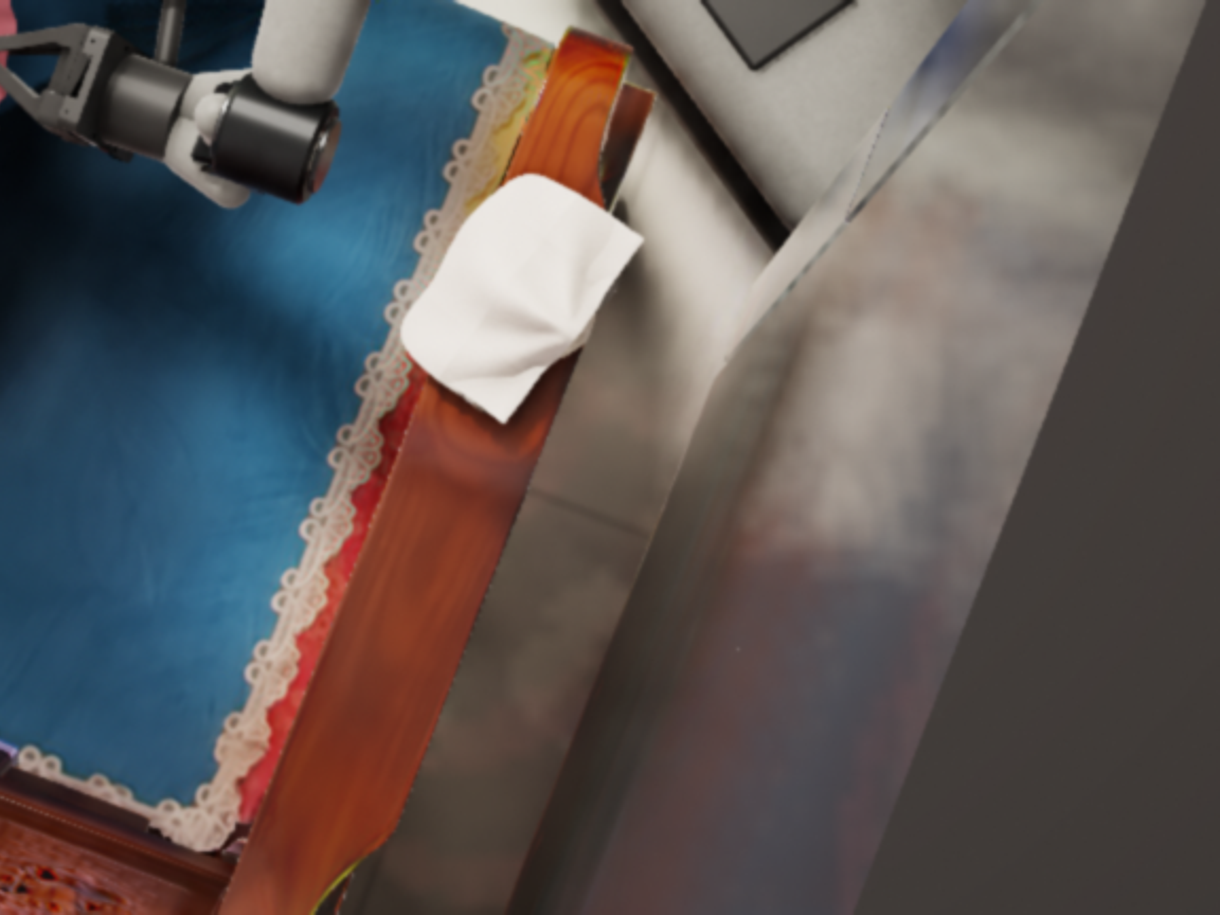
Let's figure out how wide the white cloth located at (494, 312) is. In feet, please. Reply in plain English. In reality, the white cloth located at (494, 312) is 0.3ft wide.
